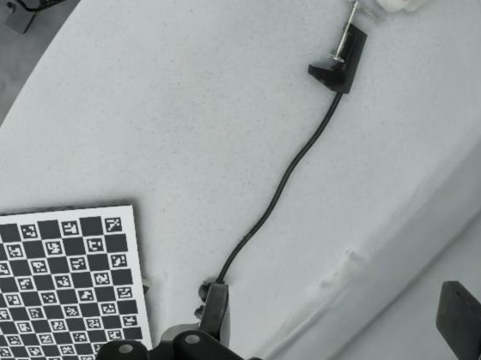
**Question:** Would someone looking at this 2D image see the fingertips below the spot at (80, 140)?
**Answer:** Yes.

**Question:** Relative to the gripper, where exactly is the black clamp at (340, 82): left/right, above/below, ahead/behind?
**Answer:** About 0.075 m right, 0.102 m up and 0.394 m forward.

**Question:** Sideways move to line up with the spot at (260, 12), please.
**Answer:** 0.030 m left or so.

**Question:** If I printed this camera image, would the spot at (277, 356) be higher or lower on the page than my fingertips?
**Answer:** The spot at (277, 356) is lower in the camera image.

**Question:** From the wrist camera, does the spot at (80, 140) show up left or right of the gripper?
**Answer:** Left, judging by the image.

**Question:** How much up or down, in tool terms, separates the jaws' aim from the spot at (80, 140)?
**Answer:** The spot at (80, 140) is 0.036 m up.

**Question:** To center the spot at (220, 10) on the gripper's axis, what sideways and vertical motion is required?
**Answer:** Aligning the claw with the spot at (220, 10) in gripper coordinates takes 0.078 m left and 0.187 m up.

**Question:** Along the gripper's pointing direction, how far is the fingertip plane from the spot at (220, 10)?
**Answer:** 0.347 m more.

